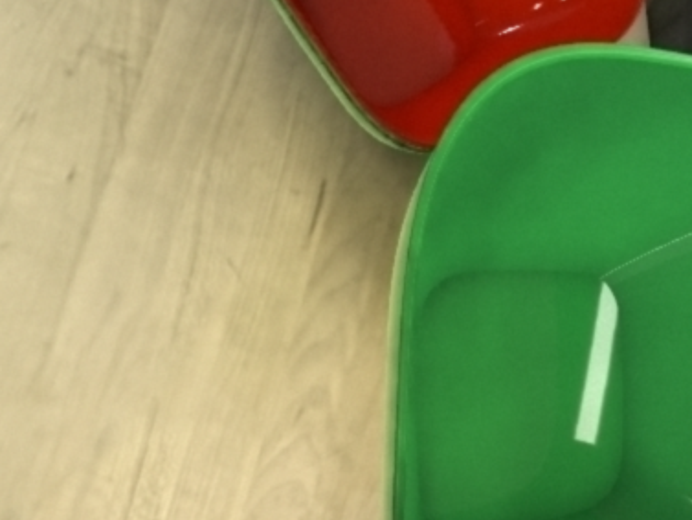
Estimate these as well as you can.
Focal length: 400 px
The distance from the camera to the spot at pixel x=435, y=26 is 27.4 cm.
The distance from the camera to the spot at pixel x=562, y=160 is 11.5 cm.
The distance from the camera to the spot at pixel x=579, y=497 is 17.1 cm.
